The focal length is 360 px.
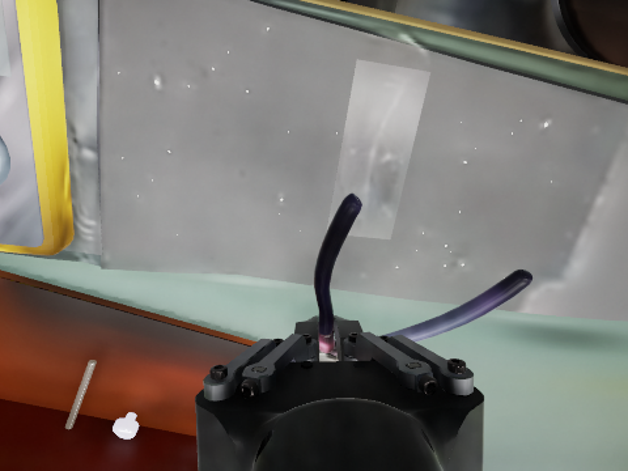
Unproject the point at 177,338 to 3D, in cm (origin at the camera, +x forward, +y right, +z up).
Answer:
(31.5, -12.2, -9.2)

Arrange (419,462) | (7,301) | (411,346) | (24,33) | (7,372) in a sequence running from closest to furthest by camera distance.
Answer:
(419,462) < (411,346) < (24,33) < (7,301) < (7,372)

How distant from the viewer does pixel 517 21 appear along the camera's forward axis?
51.2 centimetres

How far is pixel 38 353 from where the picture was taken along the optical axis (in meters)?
0.303

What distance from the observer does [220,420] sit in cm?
10.4

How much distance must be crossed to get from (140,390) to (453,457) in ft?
1.033

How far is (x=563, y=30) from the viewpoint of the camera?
427 mm

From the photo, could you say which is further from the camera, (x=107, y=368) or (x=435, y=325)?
(x=107, y=368)

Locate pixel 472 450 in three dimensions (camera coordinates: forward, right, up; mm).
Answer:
(108, 48, -65)

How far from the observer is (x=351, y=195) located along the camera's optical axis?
0.168 metres

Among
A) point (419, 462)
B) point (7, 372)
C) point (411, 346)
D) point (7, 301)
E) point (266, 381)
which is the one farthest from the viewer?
point (7, 372)

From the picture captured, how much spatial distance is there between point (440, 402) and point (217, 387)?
0.226ft

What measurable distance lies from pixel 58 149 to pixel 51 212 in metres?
0.043

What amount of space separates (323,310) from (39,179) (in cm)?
20.2

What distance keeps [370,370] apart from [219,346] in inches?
8.89

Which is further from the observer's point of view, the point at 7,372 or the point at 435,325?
the point at 7,372

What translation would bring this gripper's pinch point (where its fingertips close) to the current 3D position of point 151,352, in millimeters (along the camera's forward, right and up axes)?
(85, -154, -51)

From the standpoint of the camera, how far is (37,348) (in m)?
0.302

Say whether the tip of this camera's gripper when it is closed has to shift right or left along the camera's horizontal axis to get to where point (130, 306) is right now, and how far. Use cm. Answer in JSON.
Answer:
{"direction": "left", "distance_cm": 16.8}

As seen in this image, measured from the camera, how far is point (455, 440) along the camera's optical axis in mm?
101

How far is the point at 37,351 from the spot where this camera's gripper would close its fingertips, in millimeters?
260

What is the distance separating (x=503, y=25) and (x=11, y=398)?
725 millimetres

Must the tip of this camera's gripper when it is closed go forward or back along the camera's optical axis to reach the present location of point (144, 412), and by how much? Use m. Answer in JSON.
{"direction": "forward", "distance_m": 0.105}

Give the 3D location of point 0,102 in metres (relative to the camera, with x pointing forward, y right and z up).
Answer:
(0.208, -0.186, 0.079)

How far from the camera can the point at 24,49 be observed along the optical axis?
0.201 m

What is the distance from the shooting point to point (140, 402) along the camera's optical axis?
33.3 centimetres

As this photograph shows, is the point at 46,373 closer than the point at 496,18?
Yes
